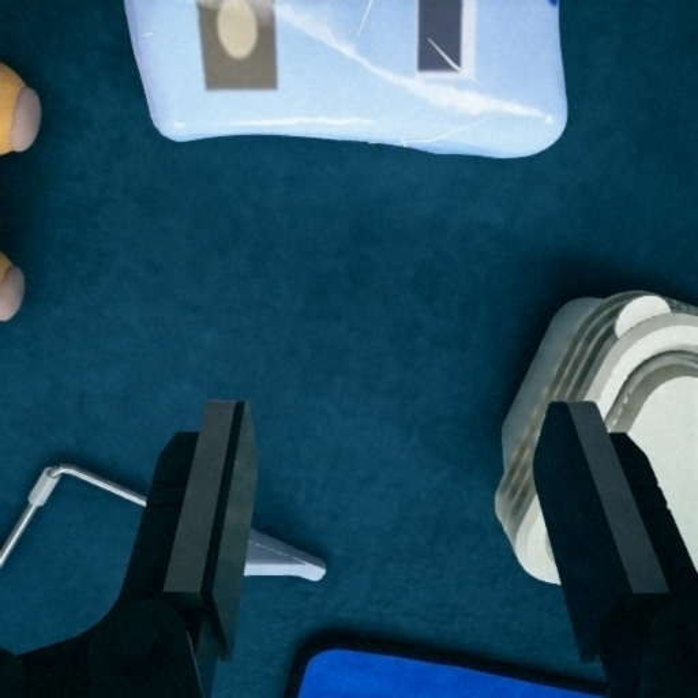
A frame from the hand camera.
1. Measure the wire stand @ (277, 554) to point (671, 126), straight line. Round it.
10 inches
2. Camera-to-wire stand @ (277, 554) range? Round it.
13 inches
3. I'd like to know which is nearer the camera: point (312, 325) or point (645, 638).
point (645, 638)
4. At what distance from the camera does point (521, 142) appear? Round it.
6 inches
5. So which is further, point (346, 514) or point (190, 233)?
point (346, 514)
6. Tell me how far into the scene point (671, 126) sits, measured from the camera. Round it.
11 inches
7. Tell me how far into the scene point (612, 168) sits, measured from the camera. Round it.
11 inches
